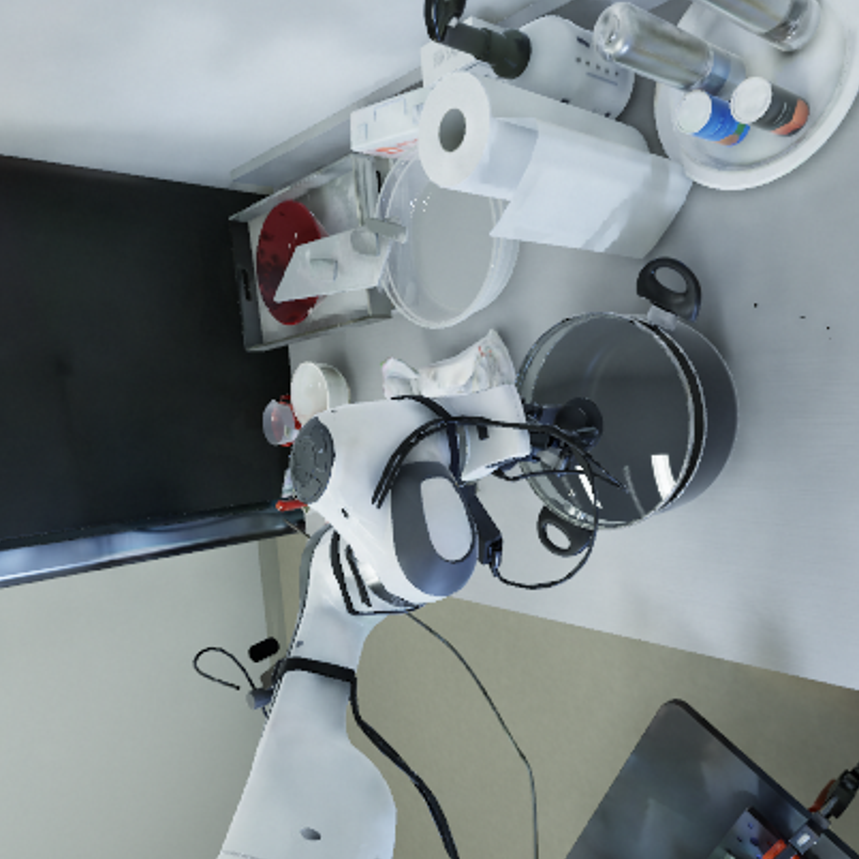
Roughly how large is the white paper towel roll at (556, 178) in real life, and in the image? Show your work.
True size ≈ 31.6 cm
Opposite edges: (418, 133), (672, 217)
Size in pixels = sqrt((672 - 418)^2 + (217 - 133)^2) = 268 px
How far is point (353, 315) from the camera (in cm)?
131.8
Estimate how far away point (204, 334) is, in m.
1.527
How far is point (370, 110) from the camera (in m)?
1.096
